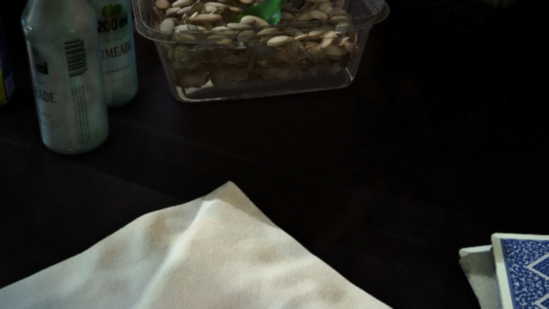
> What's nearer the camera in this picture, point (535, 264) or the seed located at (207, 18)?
Between point (535, 264) and the seed located at (207, 18), the one closer to the camera is point (535, 264).
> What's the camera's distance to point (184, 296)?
The depth of point (184, 296) is 50.5 cm.
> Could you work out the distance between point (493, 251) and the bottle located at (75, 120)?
Point (493, 251) and the bottle located at (75, 120) are 28.7 cm apart.
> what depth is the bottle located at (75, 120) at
The z-distance from the camera to the bottle located at (75, 120) is 62.4 cm.
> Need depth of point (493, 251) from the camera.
Looking through the camera, point (493, 251) is about 52.4 cm away.
